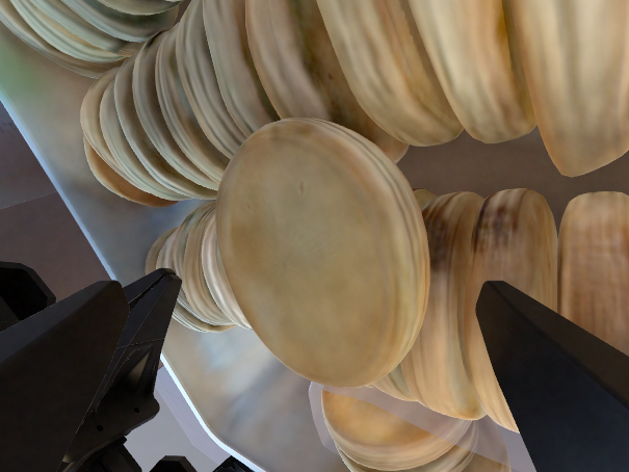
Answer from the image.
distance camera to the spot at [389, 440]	17.7 cm
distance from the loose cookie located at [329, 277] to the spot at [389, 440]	12.6 cm
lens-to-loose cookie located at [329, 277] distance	10.5 cm
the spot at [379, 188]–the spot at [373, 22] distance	4.5 cm
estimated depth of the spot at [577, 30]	6.9 cm
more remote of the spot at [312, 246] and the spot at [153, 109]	the spot at [153, 109]
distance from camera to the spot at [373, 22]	9.0 cm
